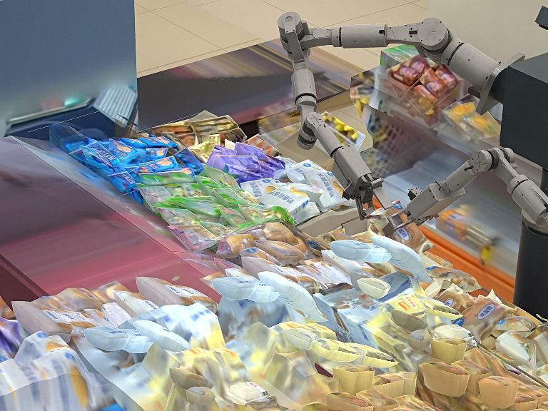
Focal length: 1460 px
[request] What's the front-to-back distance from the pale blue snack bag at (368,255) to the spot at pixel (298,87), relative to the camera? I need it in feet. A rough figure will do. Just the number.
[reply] 2
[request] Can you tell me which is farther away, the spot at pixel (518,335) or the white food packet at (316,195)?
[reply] white food packet at (316,195)
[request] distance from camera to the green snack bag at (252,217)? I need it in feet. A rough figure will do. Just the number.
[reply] 11
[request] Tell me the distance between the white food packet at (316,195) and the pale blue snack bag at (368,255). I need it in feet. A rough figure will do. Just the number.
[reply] 2
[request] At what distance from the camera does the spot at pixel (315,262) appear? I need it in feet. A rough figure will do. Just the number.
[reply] 11
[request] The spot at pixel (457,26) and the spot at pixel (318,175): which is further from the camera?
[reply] spot at pixel (457,26)
